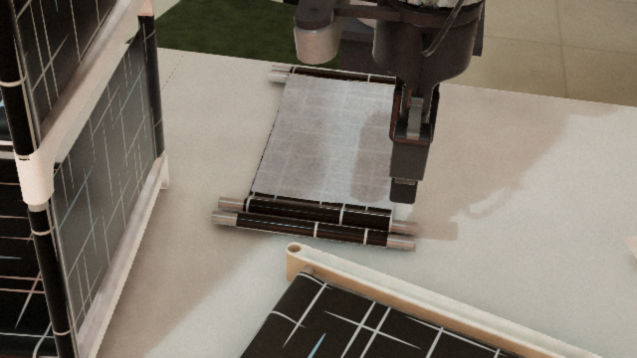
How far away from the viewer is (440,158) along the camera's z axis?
2.664 feet

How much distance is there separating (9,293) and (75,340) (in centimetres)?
11.2

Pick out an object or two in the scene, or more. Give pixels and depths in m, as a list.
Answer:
- partly rolled sheet (344,149): 0.807 m

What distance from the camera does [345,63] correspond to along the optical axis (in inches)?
42.35

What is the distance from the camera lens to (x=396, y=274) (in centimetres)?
67.8

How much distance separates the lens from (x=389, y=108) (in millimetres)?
860

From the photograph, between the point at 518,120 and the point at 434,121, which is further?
the point at 518,120

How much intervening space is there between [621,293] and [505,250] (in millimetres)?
102

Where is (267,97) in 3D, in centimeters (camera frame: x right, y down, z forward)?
(-5.6, -8.9, 88.7)

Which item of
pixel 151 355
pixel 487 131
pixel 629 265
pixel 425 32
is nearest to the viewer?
pixel 425 32

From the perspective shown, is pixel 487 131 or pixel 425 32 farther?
pixel 487 131

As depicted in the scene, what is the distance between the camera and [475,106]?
2.925 feet

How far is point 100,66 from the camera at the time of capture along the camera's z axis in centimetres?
51.3

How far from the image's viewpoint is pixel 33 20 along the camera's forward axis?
42.4 centimetres

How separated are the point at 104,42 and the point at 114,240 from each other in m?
0.162

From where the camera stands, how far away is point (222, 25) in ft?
5.289

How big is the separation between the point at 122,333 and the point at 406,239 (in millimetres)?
248

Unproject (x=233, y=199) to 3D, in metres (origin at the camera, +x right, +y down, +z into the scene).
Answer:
(-0.076, 0.018, 0.723)
